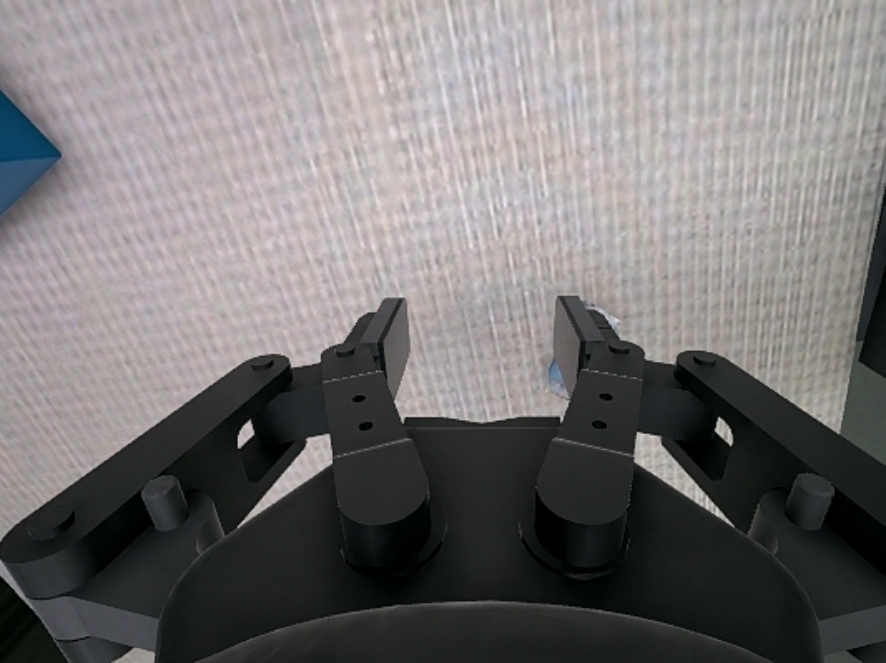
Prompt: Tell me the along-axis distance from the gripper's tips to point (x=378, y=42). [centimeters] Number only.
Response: 12.7

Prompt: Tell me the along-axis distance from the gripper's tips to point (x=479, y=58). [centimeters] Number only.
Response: 12.7

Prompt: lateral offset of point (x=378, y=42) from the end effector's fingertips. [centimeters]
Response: left: 5.2

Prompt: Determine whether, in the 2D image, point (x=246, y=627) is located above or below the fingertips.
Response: Below

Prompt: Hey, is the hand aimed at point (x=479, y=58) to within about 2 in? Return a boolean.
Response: False

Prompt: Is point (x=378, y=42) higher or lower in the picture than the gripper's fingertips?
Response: Higher

